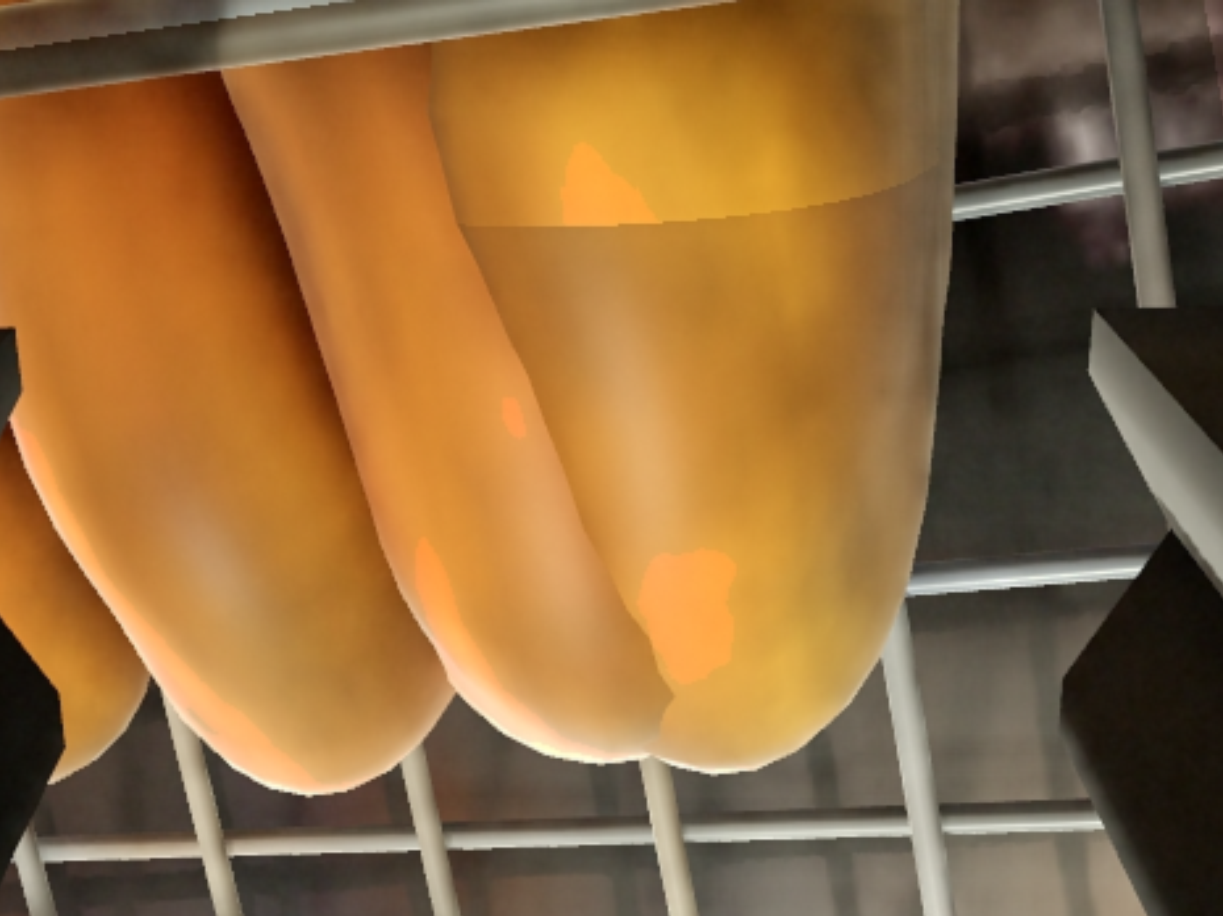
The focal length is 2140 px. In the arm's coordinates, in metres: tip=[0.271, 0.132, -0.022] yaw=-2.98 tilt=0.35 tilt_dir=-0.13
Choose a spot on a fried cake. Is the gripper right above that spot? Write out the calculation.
Fried cake: at (779, 372)
Going straight down, the gripper lands at: (709, 405)
Gap right in the picture ≈ 0.003 m
Gap up in the picture ≈ 0.001 m
Picture right, in the arm's axes = (cos(yaw), sin(yaw)) = (cos(-2.98), sin(-2.98)) = (-0.987, -0.161)
Picture up, in the arm's axes = (-sin(yaw), cos(yaw)) = (0.161, -0.987)
Move = gap right · picture right + gap up · picture up = 0.003 · (-0.987, -0.161) + 0.001 · (0.161, -0.987) = (-0.003, -0.001) m
Goal = tip + move = (0.271, 0.132) + (-0.003, -0.001) = (0.268, 0.131) m
Distance to move = √((-0.003)² + (-0.001)²) = 0.003 m
Lined up (within 0.02 m)? 0.003 < 0.02, so yes
